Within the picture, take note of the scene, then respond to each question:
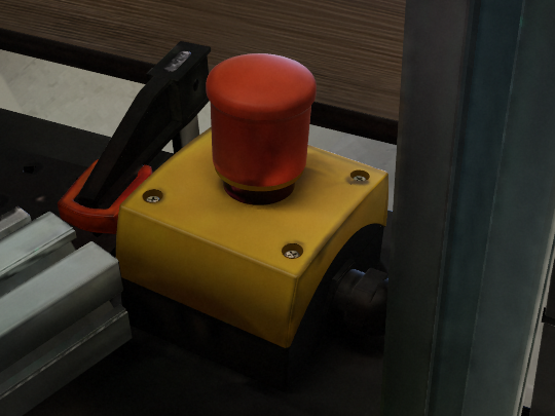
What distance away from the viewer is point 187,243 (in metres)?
0.331

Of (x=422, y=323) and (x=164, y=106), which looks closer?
(x=422, y=323)

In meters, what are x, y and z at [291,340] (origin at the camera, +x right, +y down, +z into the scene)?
(0.005, 0.046, 0.327)

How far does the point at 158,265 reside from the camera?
340 millimetres

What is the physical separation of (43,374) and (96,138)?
17.4 centimetres

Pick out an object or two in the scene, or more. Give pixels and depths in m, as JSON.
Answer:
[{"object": "yellow emergency stop box", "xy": [202, 235], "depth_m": 0.329}]

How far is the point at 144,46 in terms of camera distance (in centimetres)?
54.5

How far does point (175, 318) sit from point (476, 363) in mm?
177

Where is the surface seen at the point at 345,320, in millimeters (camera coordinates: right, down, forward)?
(25, 41, 346)

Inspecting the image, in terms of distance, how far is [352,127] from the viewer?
49.8 cm

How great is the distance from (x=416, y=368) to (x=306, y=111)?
0.139m

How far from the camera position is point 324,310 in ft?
1.143

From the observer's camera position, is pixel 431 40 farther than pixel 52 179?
No

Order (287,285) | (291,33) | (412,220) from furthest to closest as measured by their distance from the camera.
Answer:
(291,33)
(287,285)
(412,220)

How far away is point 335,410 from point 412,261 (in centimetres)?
16.6

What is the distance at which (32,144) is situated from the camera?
46.4 centimetres

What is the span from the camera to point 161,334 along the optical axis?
36.1cm

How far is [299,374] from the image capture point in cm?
35.1
